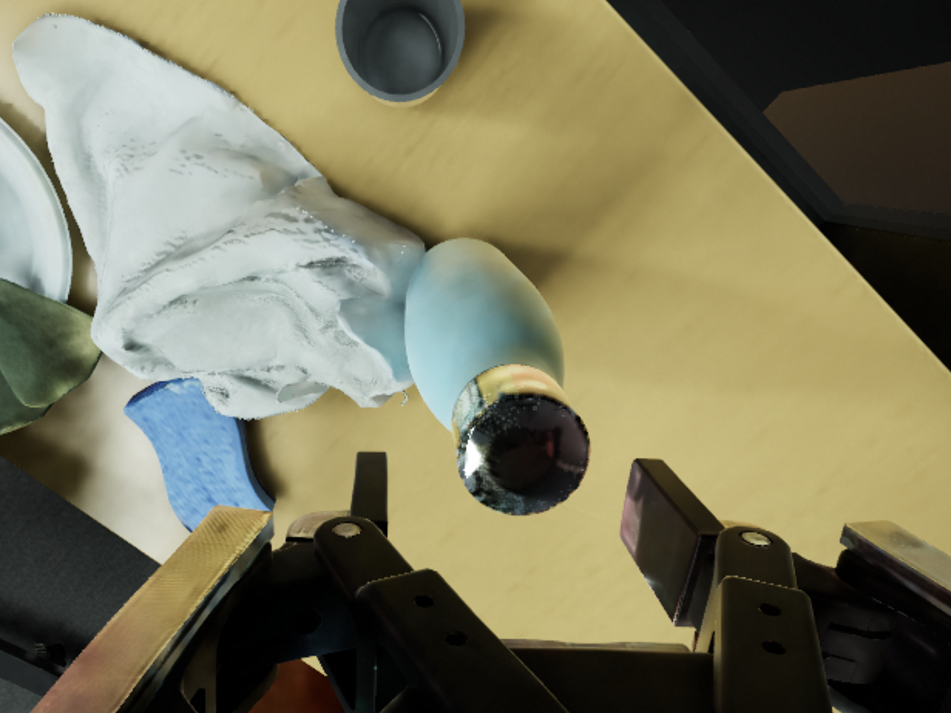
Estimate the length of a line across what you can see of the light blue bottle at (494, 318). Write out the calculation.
Physical size ≈ 6.0 cm
Edge pixels: (406, 352), (544, 300)
Size in pixels = √((544 - 406)² + (352 - 300)²) = 147 px
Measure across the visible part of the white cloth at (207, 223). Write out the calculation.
Physical size ≈ 16.2 cm
Edge pixels: (106, 356), (278, 132)
Size in pixels = √((278 - 106)² + (356 - 132)²) = 282 px
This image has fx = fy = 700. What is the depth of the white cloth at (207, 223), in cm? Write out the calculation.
Depth = focal length · physical size / size in pixels = 700 · 16.2 / 282 = 40.2 cm
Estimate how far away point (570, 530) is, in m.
0.50
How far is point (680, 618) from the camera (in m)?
0.14
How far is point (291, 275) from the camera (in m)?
0.37
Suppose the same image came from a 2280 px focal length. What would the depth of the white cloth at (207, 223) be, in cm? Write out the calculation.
Depth = focal length · physical size / size in pixels = 2280 · 16.2 / 282 = 131.0 cm
